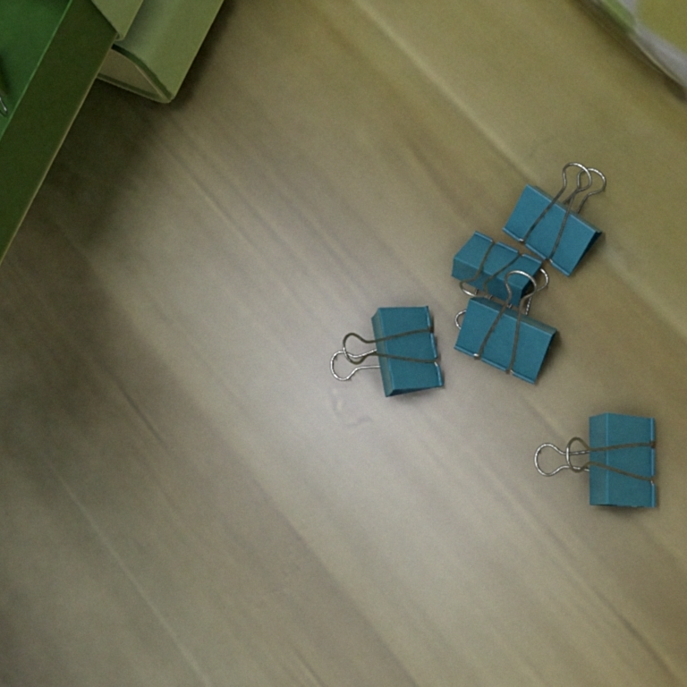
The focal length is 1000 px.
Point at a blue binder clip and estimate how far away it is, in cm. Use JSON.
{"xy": [540, 219], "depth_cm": 51.8}
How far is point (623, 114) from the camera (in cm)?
53.4
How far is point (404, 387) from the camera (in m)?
0.514
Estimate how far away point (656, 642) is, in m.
0.481
